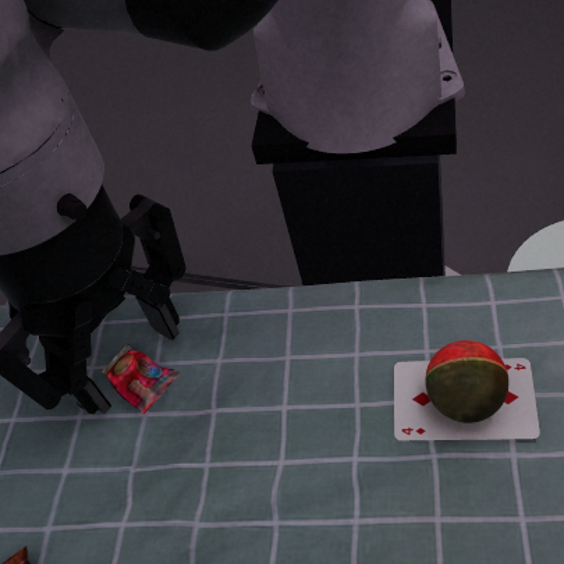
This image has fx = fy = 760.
Along the camera's viewing axis, the red candy packet seen at column 142, row 379 is 52.4 cm out.
The distance from the camera to the surface at column 375, row 346 is 51.3 cm.
Depth-wise, of the surface at column 429, row 181 and the surface at column 525, row 333, the nearer is the surface at column 525, row 333.
The estimated depth of the surface at column 163, row 440 from the camera is 49.9 cm.
The surface at column 326, row 463 is at a depth of 46.5 cm.
The real-world distance between the surface at column 525, row 333 and the red candy packet seen at column 142, row 379 is approximately 26.0 cm.
The distance separating the surface at column 302, row 302 and the surface at column 326, row 463 is roughly 12.5 cm.
